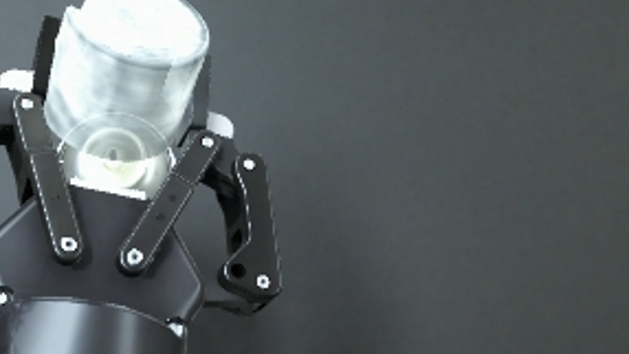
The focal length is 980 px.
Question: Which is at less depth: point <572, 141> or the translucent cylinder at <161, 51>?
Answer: The translucent cylinder at <161, 51>

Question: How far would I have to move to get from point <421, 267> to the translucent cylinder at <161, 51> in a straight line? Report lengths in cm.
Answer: About 32.8 centimetres

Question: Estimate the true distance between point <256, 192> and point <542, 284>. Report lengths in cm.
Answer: About 33.0 centimetres

